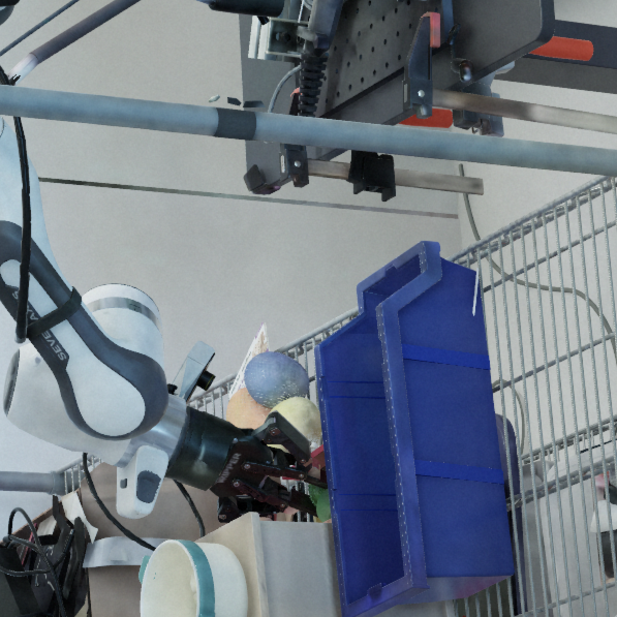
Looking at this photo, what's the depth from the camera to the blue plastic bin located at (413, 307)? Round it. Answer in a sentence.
I'd say 3.2 meters.
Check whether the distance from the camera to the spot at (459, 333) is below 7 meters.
Yes.
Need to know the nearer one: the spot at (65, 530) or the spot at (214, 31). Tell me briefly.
The spot at (65, 530), I think.
